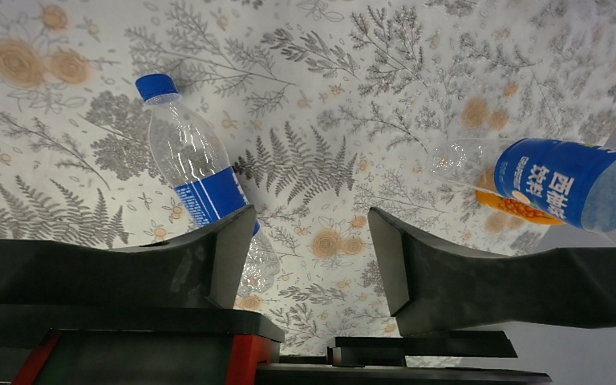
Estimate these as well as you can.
Relative to the camera, the clear plastic bottle @ (202,190) sits at a depth of 19.0 cm.
Along the camera's viewing axis, the point at (340,34) is 22.4 cm out.
distance from the clear plastic bottle @ (202,190) to the point at (512,204) is roughly 36.0 cm
The camera is separated from the point at (607,360) by 31.0 cm.
